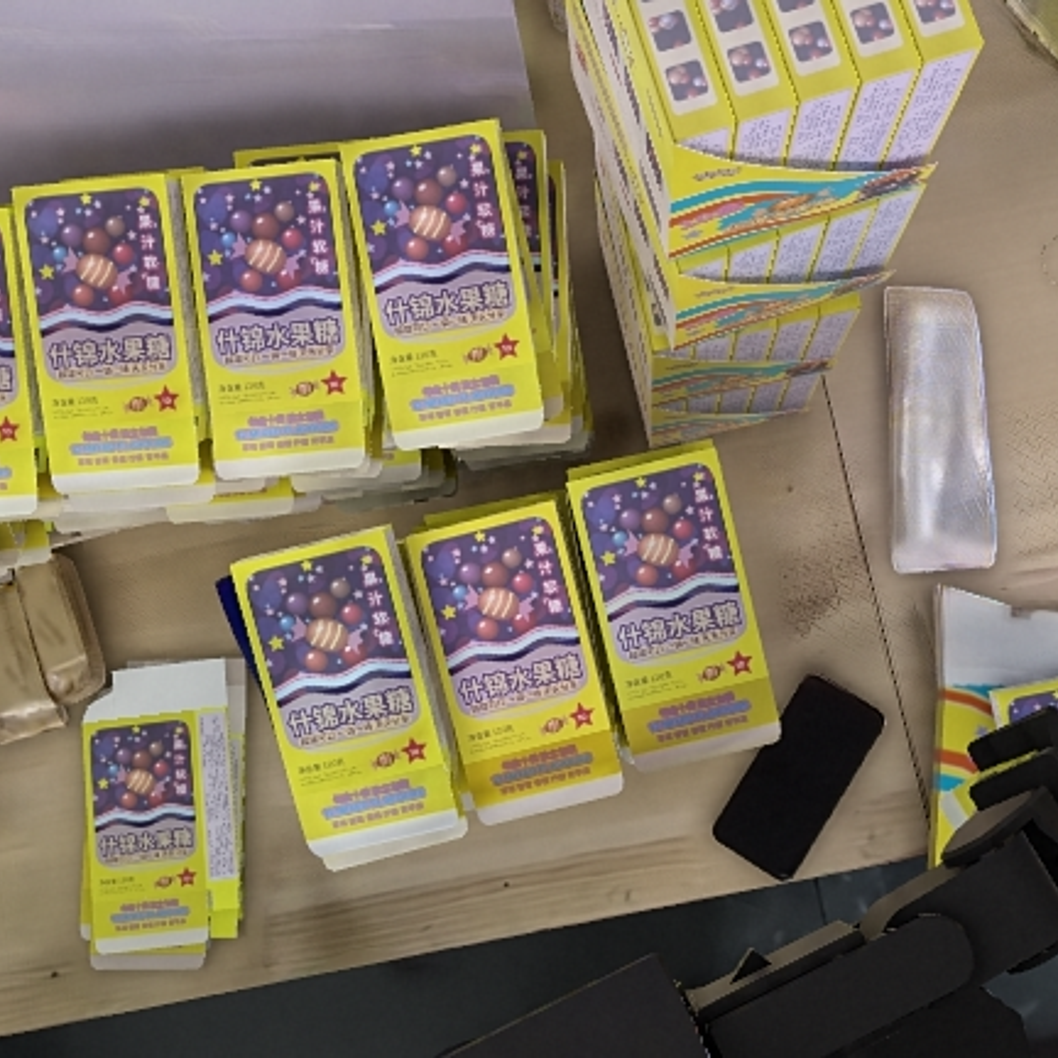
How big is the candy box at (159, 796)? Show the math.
Physical span ~ 23.4 cm
Endpoints: (152, 666), (169, 947)
Span in the image = sqrt((169 - 152)**2 + (947 - 666)**2) = 282 px
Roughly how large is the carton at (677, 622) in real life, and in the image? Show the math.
Physical span ~ 19.1 cm
Endpoints: (640, 465), (710, 756)
Span in the image = sqrt((710 - 640)**2 + (756 - 465)**2) = 299 px
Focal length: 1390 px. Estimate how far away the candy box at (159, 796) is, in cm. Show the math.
Distance from the camera = focal length * physical span / span in the image = 1390 * 23.4 / 282 = 115.3 cm
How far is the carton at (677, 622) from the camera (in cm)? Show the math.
Distance from the camera = focal length * physical span / span in the image = 1390 * 19.1 / 299 = 88.8 cm
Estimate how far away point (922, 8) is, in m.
0.623
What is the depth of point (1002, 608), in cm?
113.9
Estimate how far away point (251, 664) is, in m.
1.144
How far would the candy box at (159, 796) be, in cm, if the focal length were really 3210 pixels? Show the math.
Distance from the camera = focal length * physical span / span in the image = 3210 * 23.4 / 282 = 266.4 cm
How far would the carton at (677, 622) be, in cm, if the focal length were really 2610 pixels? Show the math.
Distance from the camera = focal length * physical span / span in the image = 2610 * 19.1 / 299 = 166.7 cm
